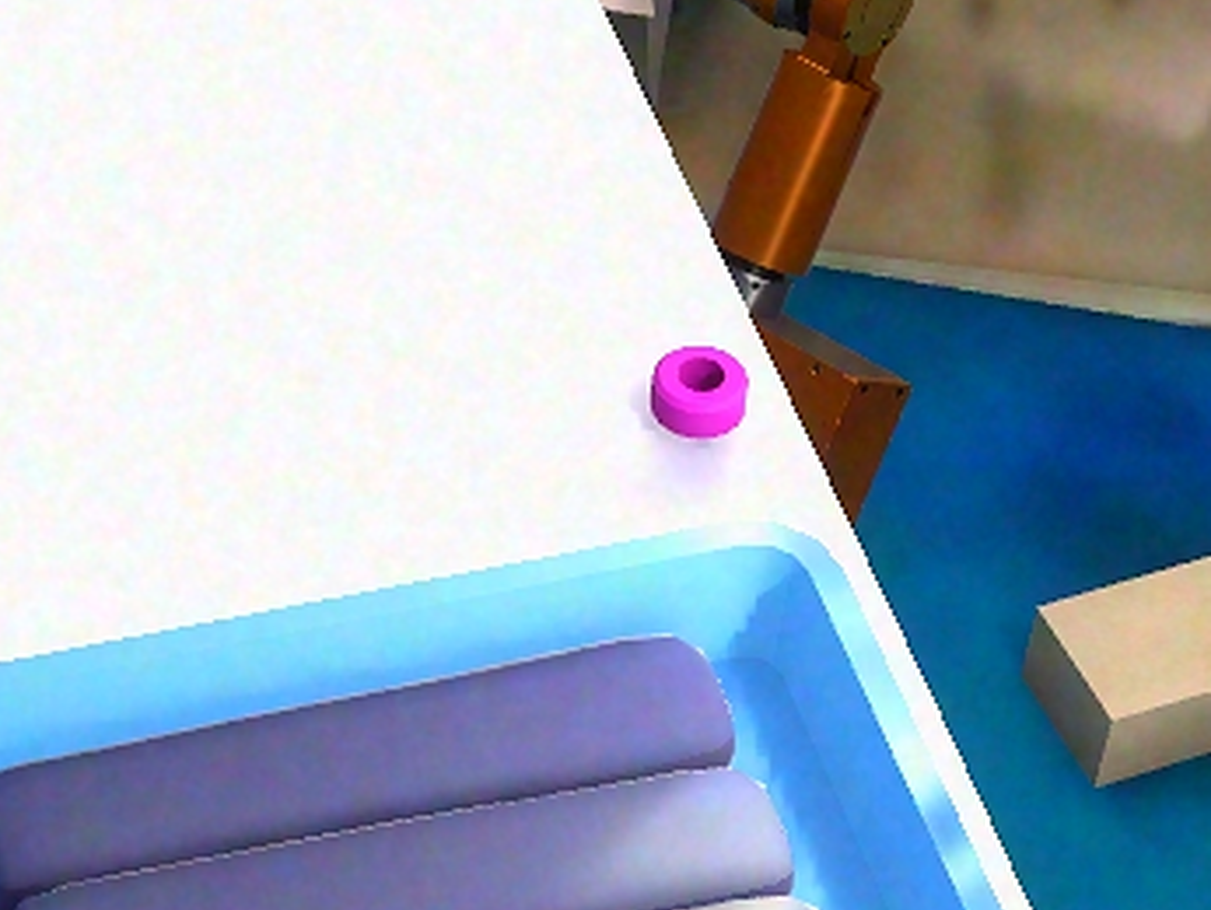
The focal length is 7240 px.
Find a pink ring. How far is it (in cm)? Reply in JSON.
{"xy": [694, 407], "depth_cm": 237.1}
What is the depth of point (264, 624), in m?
2.25
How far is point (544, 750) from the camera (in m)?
2.23
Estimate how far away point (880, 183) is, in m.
3.11
